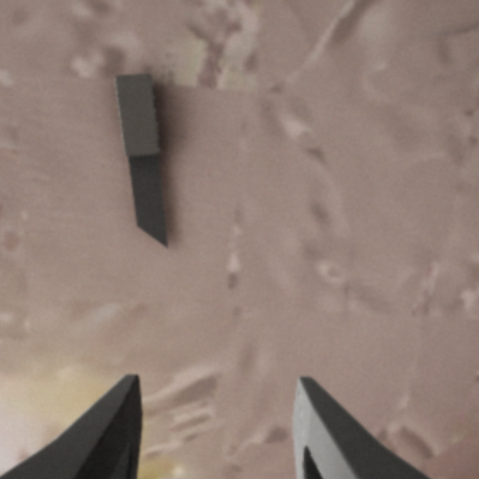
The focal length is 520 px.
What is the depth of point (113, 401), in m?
0.093
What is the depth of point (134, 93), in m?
0.198
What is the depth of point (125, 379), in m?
0.105
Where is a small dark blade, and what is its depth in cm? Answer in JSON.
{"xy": [144, 116], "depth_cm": 20.1}
